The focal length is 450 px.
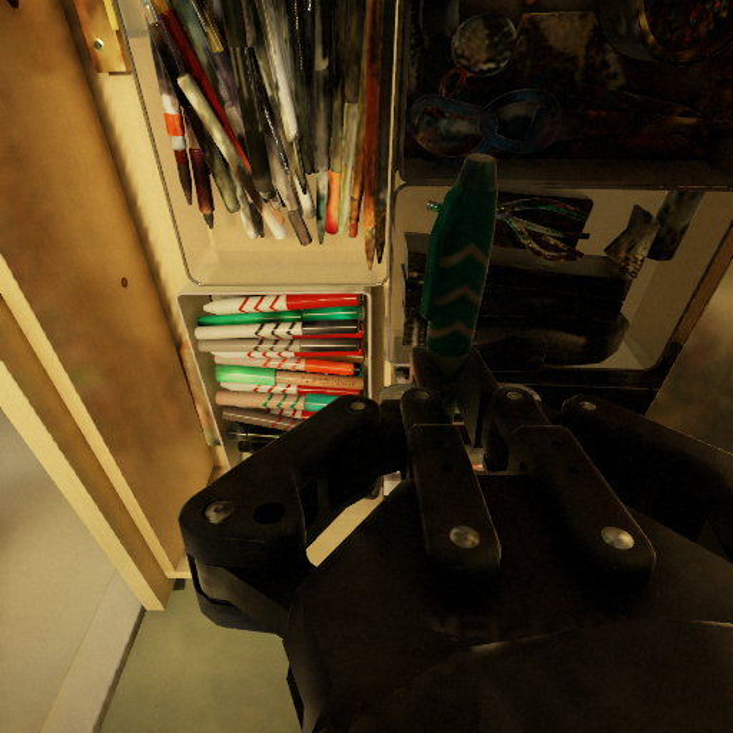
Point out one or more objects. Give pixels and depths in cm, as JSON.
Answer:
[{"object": "dark pen", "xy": [173, 56], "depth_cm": 24.8}]

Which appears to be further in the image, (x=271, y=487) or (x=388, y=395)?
(x=388, y=395)

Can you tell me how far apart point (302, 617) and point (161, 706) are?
1.556ft

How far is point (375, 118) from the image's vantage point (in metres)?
0.266

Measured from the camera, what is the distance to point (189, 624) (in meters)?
0.465

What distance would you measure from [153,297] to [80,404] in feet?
0.423

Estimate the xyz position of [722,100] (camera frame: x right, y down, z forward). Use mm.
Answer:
(231, -172, 289)

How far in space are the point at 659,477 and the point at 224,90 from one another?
0.288m

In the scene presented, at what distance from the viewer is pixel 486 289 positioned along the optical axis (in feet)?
1.125

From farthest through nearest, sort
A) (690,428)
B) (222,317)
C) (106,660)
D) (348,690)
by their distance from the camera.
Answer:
(106,660) → (222,317) → (690,428) → (348,690)

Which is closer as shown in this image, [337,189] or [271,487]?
[271,487]

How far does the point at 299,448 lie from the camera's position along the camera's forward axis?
4.05 inches

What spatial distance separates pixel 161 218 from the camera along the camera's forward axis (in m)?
0.355

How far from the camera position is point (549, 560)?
0.077 metres

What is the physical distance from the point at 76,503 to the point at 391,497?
1.106ft

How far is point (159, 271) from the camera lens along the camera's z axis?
0.385m

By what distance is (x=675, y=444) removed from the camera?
0.105 metres

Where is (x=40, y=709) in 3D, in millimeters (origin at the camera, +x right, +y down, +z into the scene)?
(-307, 324, 420)
